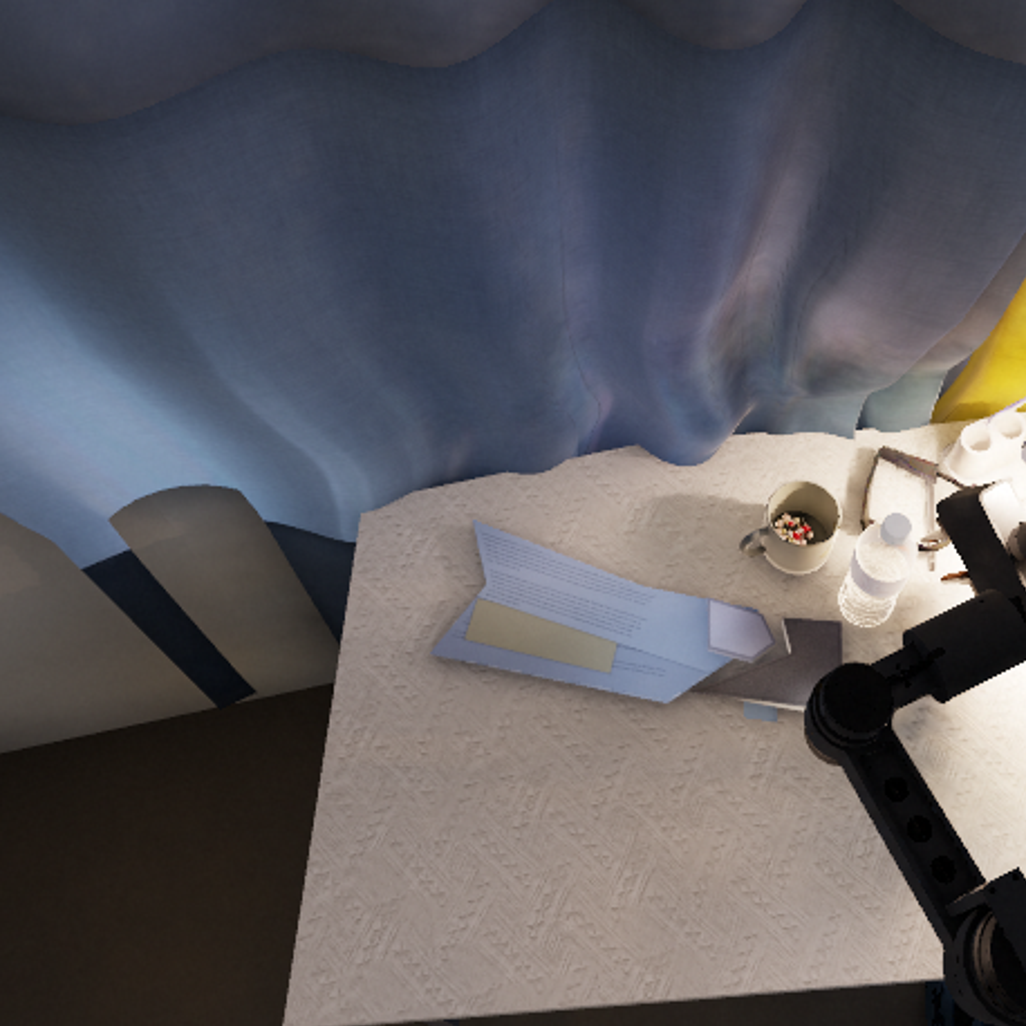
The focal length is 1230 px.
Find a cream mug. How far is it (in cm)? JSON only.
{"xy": [778, 549], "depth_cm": 145.3}
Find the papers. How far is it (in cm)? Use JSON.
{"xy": [621, 623], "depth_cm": 144.7}
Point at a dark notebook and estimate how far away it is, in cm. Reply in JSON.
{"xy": [791, 686], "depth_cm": 140.4}
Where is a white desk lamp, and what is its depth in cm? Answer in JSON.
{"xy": [1000, 440], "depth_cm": 151.0}
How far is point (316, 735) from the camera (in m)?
2.15
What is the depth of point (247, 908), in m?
2.01
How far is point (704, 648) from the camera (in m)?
1.43
